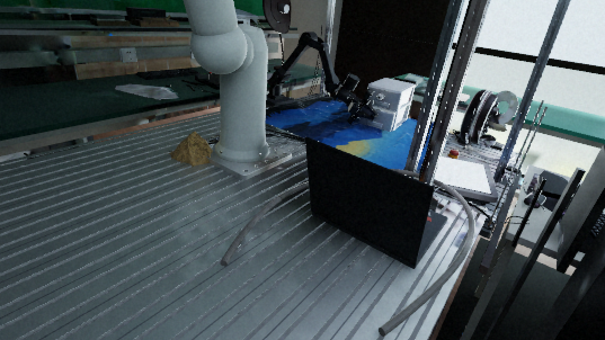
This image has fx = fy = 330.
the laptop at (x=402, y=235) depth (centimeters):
63.2
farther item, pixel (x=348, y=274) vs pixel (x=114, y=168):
pixel (x=114, y=168)
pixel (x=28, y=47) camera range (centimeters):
167.0
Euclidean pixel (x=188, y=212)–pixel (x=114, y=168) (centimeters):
30.8
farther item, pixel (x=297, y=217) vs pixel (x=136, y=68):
pixel (x=136, y=68)
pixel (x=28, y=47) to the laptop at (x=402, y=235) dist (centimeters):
200.8
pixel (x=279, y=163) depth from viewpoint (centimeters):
103.7
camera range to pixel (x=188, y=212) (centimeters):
77.7
